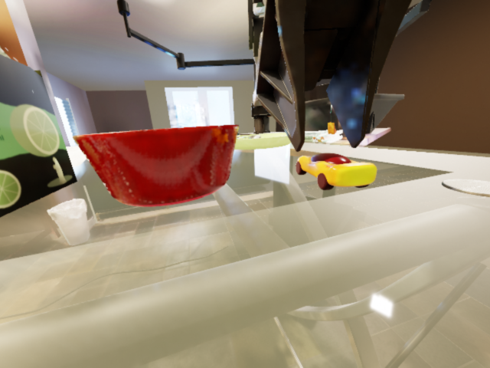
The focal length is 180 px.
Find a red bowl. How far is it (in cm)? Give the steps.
Location: (192, 171)
Edge pixels: (95, 172), (231, 162)
Span in pixels = √((231 - 95)² + (172 - 162)²) = 136 px
Real span ≈ 8.8 cm
Depth = focal length · real span / span in pixels = 180 · 8.8 / 136 = 11.6 cm
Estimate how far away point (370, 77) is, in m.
0.123
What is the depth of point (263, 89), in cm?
17.2
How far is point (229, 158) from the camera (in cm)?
13.1
